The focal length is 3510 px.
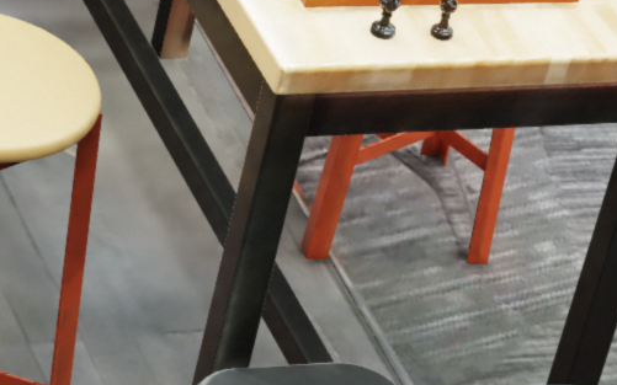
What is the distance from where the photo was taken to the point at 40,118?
14.867ft

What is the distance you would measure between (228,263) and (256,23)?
12.76 inches

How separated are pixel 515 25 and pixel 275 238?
1.306ft

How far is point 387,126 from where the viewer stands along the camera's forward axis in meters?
4.294

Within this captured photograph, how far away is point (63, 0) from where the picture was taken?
6072 millimetres

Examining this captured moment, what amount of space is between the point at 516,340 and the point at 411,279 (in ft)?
0.665

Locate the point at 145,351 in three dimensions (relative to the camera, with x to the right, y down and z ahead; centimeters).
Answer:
(-24.5, 23.9, 530.5)

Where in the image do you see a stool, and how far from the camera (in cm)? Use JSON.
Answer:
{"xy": [334, 165], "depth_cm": 549.7}

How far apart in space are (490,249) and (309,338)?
0.897m

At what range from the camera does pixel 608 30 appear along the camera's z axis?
4393 millimetres

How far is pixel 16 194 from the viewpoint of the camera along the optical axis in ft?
18.272

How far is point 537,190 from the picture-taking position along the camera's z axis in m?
5.890

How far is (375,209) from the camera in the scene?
5.742 metres

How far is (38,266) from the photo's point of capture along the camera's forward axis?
5426 mm

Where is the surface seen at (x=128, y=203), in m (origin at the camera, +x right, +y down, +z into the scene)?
(-0.286, 0.018, 5.613)
